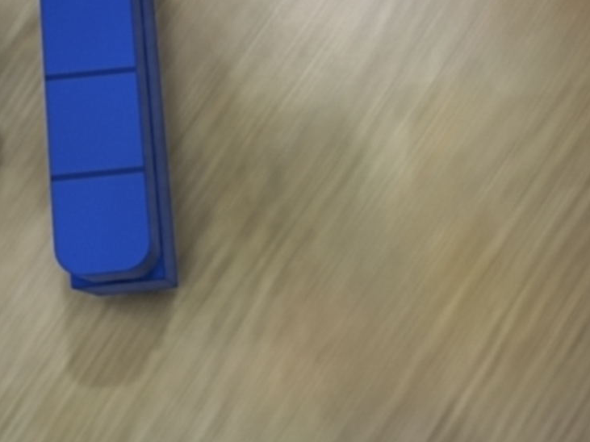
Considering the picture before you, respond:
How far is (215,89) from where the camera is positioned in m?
0.27

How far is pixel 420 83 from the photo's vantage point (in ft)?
0.91

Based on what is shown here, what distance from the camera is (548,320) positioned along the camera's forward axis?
0.868ft

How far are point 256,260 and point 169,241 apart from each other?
0.04 m

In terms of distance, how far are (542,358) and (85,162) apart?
0.18 meters

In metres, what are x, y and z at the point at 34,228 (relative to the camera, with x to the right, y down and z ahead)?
(-0.099, 0.003, 0.260)

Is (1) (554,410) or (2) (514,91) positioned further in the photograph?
(2) (514,91)

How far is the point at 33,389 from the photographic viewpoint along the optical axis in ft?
0.82

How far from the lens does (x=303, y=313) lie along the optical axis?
0.853ft

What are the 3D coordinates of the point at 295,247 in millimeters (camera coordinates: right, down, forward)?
(0, 10, 264)

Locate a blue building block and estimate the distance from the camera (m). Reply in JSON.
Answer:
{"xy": [92, 239], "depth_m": 0.203}

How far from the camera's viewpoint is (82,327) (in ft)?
0.84

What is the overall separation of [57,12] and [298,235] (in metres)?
0.12

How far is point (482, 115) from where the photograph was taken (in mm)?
277

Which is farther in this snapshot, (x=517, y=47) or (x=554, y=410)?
(x=517, y=47)

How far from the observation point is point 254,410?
0.831 ft

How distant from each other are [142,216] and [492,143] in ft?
0.47
